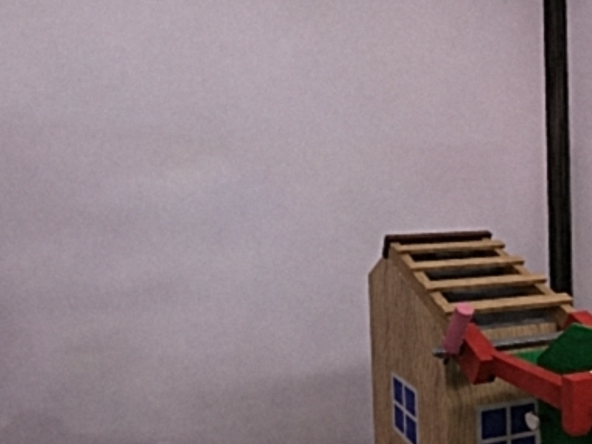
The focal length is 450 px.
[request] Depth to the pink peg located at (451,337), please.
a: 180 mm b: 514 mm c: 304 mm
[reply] c
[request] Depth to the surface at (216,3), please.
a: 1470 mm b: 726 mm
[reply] b
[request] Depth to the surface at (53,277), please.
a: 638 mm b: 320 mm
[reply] a
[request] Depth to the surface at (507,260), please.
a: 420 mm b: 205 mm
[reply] a
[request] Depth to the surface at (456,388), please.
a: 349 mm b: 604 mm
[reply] a
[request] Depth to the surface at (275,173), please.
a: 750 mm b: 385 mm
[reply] a
